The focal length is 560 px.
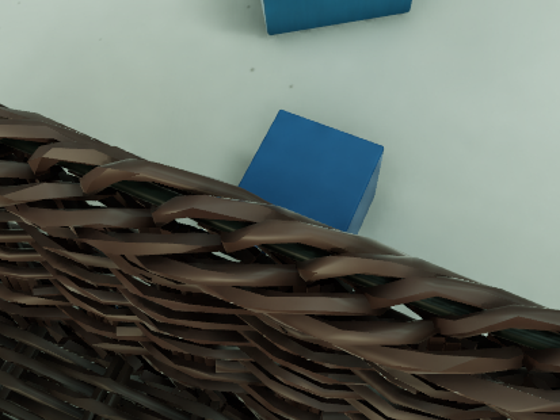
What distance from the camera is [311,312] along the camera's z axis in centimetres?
8.7

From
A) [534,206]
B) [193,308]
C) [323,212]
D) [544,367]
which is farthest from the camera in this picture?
[534,206]

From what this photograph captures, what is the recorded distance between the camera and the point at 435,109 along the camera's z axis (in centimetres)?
17.8

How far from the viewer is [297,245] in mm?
92

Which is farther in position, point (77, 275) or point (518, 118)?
point (518, 118)

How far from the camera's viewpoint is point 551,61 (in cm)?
18.2

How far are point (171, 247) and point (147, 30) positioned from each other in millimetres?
131

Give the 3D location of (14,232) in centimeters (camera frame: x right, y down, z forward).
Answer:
(-5.8, 0.5, 12.3)

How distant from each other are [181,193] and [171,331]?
35 millimetres

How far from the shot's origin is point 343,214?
0.440 feet

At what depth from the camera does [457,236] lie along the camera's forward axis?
160mm

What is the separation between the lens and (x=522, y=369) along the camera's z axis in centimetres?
9.1

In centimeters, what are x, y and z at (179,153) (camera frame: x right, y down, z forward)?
(-3.1, -1.8, 17.8)

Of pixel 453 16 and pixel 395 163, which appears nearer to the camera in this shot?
pixel 395 163

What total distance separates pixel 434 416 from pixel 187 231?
57mm

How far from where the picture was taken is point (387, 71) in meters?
0.18
